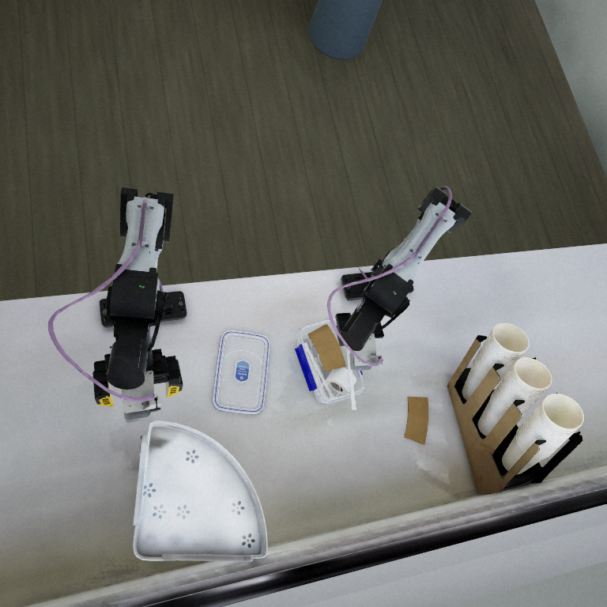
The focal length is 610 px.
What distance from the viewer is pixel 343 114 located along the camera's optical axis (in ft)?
9.496

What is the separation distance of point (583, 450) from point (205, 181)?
175.6 centimetres

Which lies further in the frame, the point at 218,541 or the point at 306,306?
the point at 306,306

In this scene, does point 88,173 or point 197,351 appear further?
point 88,173

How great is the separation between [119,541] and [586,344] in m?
1.365

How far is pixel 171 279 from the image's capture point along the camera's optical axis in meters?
2.392

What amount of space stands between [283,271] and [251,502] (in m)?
1.493

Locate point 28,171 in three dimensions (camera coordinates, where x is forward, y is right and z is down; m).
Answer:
(2.408, -1.082, -0.519)

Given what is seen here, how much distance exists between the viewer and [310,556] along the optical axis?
107.7cm

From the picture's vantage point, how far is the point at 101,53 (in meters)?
2.689

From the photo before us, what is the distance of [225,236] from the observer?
251.6cm

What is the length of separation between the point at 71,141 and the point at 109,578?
1.823 metres

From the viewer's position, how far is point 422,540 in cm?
111.6

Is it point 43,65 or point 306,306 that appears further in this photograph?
point 43,65

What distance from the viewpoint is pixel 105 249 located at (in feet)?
7.779

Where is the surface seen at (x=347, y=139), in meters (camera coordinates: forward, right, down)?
(2.848, 0.204, -0.764)

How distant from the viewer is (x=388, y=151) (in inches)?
113.46
